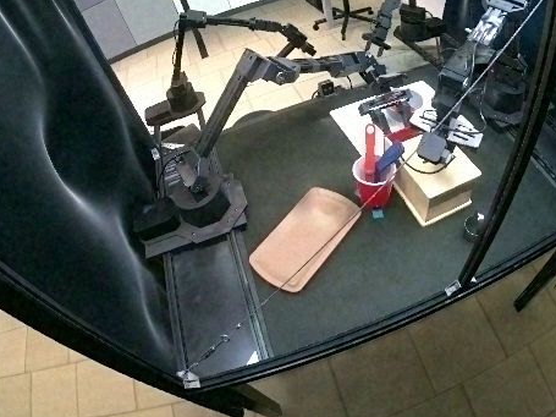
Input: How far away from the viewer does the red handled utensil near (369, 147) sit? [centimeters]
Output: 79.0 cm.
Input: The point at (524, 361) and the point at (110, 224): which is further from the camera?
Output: The point at (524, 361).
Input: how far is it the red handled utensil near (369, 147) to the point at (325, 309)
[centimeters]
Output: 36.7 cm.
